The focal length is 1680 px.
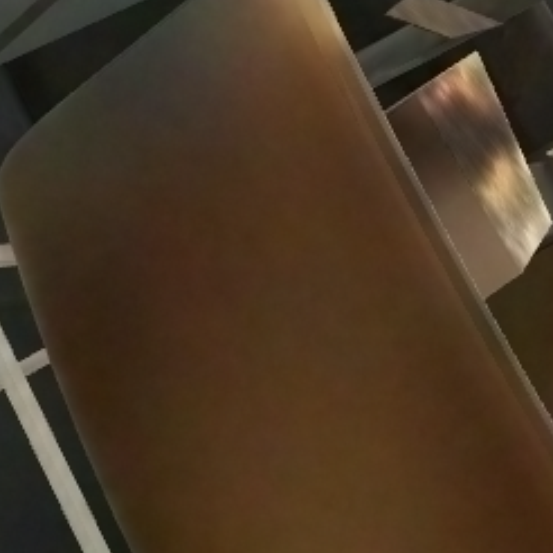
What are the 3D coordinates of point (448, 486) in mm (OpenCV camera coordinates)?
(67, 82, 665)

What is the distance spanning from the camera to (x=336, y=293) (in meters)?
0.68

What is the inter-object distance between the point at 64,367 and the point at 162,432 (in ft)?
0.29

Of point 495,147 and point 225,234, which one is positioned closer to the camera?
point 225,234

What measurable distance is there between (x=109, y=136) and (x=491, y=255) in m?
0.18

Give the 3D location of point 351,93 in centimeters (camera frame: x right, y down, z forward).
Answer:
(3.0, -7.3, 67.4)

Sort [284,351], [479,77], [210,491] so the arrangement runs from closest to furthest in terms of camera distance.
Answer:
[284,351] → [210,491] → [479,77]

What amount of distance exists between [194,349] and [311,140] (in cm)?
12.2

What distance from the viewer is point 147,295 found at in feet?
2.50

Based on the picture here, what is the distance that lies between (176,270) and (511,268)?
0.15 metres

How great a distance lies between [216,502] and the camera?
757 mm

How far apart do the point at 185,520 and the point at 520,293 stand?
31.4cm

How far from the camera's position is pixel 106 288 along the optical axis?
2.579 ft

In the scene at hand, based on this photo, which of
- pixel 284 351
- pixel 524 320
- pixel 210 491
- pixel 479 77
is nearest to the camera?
pixel 284 351

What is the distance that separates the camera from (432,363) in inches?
25.84

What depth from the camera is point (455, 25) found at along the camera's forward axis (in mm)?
874

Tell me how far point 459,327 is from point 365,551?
0.11 metres

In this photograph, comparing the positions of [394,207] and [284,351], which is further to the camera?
[284,351]

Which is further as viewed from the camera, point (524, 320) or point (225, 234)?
point (524, 320)

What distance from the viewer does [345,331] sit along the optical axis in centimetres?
68.3

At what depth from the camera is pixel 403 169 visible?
67.0 cm

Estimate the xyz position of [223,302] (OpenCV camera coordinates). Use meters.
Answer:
(-0.023, 0.011, 0.728)

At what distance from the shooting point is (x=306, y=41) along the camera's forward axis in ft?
2.23
